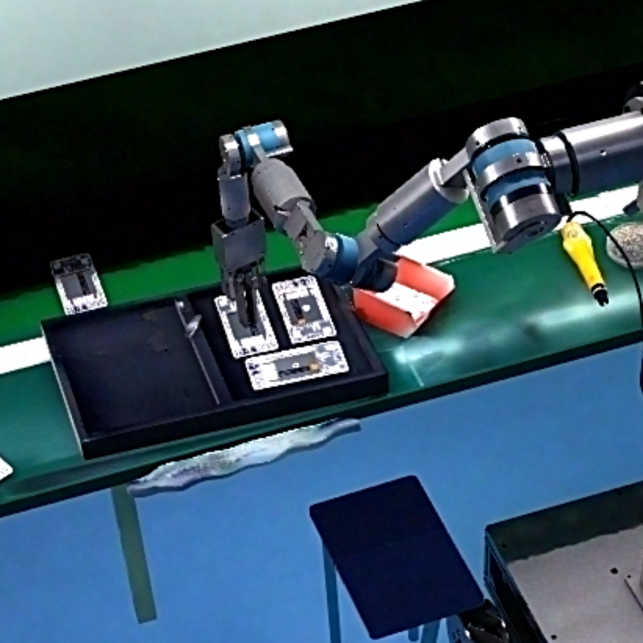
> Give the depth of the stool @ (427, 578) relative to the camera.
I'd say 3.02 metres.
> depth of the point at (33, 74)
Depth: 2.66 metres.
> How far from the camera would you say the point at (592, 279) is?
Depth: 3.05 metres.
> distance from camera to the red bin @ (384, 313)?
Approximately 2.99 metres.
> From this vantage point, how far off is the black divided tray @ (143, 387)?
The black divided tray @ (143, 387) sits about 2.91 metres away.
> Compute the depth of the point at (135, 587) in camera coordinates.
Depth: 3.47 metres.
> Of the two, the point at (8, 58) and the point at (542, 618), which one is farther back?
The point at (542, 618) is deeper.
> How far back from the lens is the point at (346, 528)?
About 3.12 metres from the camera.
